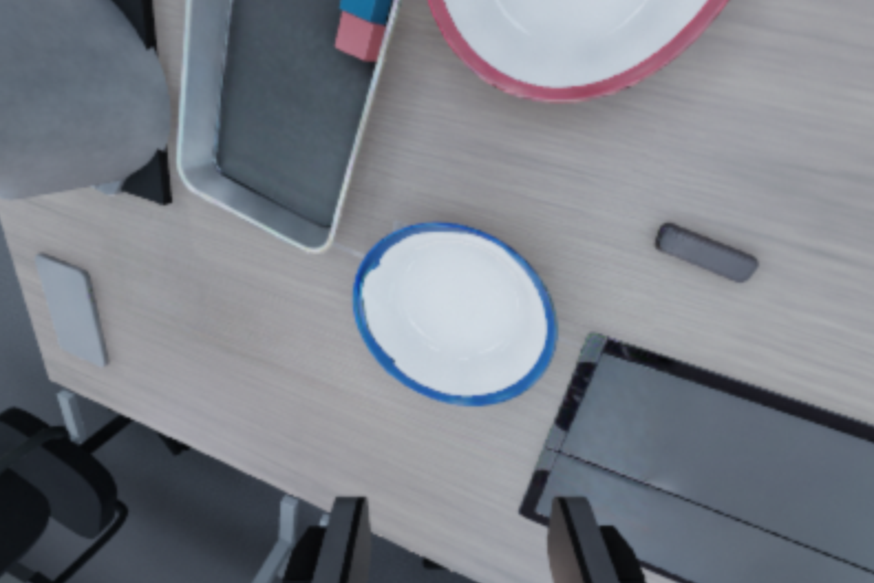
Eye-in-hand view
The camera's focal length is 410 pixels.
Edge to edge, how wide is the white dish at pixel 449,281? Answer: 0.143 m
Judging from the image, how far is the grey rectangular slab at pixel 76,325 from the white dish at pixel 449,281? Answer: 0.455 m
